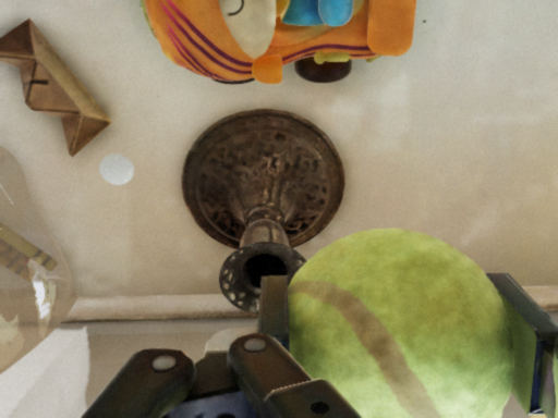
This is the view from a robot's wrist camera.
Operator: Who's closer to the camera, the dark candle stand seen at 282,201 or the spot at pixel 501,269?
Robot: The dark candle stand seen at 282,201.
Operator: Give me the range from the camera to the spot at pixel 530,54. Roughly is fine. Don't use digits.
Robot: Thirty centimetres.
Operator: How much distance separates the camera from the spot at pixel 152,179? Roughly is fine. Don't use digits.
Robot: Thirty-three centimetres.
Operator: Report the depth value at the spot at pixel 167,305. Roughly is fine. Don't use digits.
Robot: Thirty-seven centimetres.
